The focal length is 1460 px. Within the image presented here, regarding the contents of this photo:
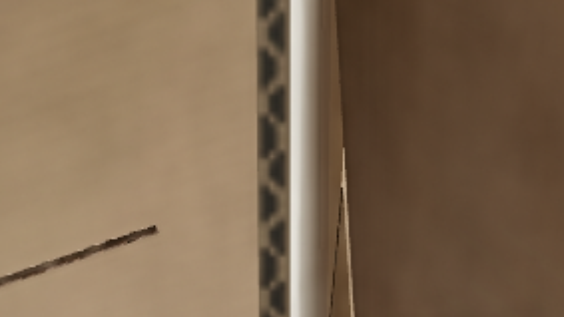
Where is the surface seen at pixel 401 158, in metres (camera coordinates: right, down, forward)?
(0.019, 0.000, 0.231)

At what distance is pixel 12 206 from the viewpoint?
54.9 centimetres

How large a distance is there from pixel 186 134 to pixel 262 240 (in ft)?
1.35

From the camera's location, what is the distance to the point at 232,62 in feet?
1.76

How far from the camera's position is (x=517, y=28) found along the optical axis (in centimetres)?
18.7

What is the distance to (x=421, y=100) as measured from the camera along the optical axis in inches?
8.62

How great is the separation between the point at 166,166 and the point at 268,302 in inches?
16.27

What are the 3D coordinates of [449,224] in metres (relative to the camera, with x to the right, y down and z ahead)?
(0.025, 0.010, 0.220)

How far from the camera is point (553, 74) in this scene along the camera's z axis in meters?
0.18

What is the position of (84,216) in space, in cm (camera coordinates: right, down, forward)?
(-7.4, 2.2, 55.3)

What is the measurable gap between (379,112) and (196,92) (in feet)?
1.01

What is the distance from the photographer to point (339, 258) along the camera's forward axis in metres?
0.49

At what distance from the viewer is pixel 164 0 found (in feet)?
1.72

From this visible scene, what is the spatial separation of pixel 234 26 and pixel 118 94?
49 mm

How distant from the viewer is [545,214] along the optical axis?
0.628 feet

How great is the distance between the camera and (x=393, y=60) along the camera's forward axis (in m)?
0.23
